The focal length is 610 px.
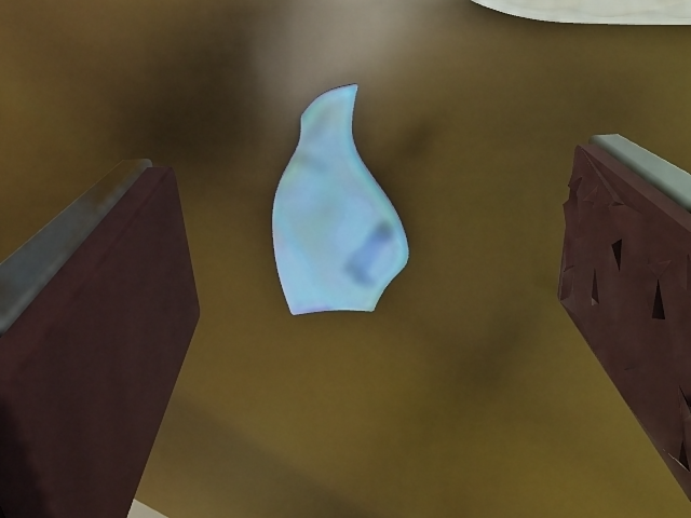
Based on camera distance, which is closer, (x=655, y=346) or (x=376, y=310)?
(x=655, y=346)

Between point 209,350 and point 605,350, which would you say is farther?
point 209,350

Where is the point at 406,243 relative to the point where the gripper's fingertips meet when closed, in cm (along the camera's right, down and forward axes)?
(1.1, -0.1, 6.6)

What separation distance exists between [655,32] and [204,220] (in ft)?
0.351

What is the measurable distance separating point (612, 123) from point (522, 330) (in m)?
0.056

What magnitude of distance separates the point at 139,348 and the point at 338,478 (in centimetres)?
13.7

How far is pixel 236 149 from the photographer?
13.8 cm

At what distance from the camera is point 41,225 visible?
0.146 meters

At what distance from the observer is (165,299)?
67mm

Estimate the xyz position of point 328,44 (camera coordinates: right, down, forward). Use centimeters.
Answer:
(-0.4, -4.5, 12.8)

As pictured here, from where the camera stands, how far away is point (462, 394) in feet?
0.550

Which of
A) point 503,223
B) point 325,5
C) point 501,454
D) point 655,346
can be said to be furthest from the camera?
point 501,454

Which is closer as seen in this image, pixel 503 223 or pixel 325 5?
pixel 325 5

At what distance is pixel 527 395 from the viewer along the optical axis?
0.551 ft

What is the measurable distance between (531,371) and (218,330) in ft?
0.276

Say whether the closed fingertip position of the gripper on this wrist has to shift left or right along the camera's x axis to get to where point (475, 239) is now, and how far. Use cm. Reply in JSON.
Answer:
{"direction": "right", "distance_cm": 2.8}

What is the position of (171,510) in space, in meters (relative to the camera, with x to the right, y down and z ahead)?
(-0.053, 0.077, 0.187)

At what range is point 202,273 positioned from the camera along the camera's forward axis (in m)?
0.151

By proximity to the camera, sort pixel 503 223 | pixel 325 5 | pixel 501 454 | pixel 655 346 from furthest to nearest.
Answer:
1. pixel 501 454
2. pixel 503 223
3. pixel 325 5
4. pixel 655 346

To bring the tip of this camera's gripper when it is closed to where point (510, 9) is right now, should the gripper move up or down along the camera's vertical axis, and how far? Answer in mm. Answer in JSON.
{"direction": "up", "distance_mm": 47}

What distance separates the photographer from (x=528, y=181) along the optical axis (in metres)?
0.141

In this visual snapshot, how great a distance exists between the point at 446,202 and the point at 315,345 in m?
0.051

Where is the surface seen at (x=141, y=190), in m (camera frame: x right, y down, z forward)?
(-0.022, -0.007, 0.065)

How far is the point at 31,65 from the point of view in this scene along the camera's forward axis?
0.130 m

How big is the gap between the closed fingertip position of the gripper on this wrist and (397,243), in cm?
6.7

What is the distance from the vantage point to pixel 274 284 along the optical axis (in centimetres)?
15.3

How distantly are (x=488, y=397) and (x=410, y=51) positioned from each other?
9.5 cm
